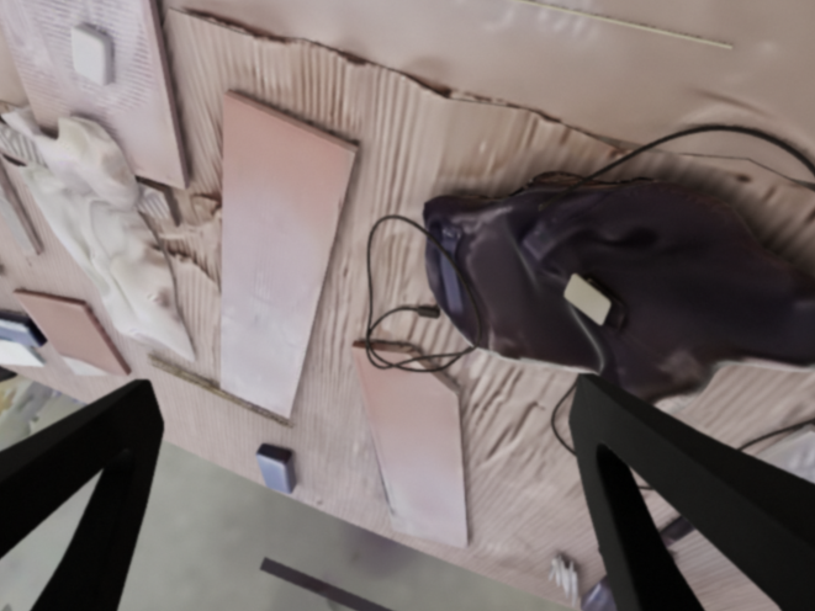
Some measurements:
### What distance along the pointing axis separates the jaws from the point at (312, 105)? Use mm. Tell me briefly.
Approximately 356 mm.

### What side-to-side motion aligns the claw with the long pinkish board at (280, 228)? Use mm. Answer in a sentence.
I'd say 86 mm left.

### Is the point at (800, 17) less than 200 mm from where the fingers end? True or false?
False

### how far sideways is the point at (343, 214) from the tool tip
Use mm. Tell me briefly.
26 mm left or so.

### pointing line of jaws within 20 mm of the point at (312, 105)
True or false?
False

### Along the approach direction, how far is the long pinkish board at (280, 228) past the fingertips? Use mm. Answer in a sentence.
It's 382 mm.

